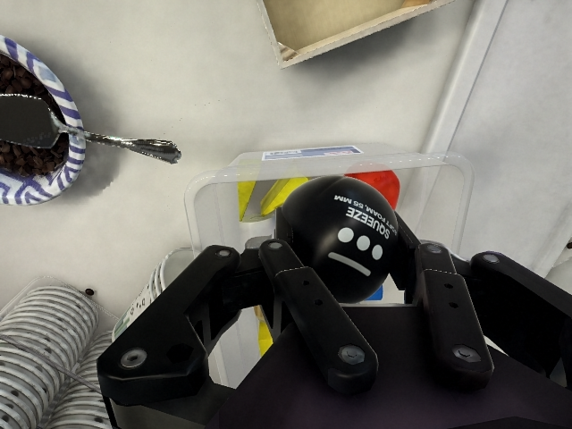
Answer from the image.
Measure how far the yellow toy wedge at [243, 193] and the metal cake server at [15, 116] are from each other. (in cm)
roughly 20.5 cm
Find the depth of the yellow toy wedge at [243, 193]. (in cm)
Close to 33.1 cm.
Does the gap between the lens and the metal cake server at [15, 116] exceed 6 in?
yes
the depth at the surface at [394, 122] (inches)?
Roughly 13.2 in.
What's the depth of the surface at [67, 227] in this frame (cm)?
It's roughly 37.5 cm from the lens.
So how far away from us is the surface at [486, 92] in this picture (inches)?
That's 12.5 in.
